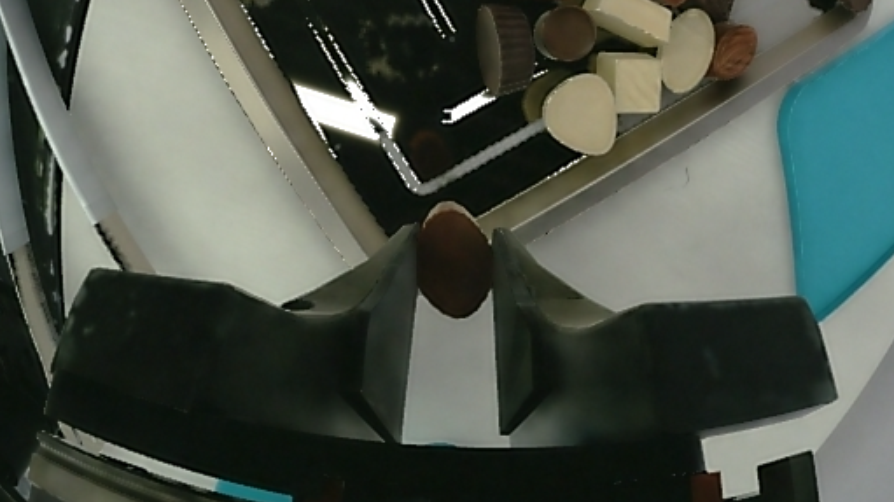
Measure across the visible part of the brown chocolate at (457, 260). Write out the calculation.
Physical span ≈ 2.4 cm
Edge pixels: (416, 260), (493, 260)
Span in pixels = 493 − 416 = 77 px
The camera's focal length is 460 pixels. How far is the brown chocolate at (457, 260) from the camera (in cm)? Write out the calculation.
Distance from the camera = focal length × physical span / span in pixels = 460 × 2.4 / 77 = 14.3 cm
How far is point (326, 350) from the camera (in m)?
0.060
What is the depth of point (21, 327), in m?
0.181
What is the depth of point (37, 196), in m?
0.170
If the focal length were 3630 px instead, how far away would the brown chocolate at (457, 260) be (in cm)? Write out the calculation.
Distance from the camera = focal length × physical span / span in pixels = 3630 × 2.4 / 77 = 113.1 cm
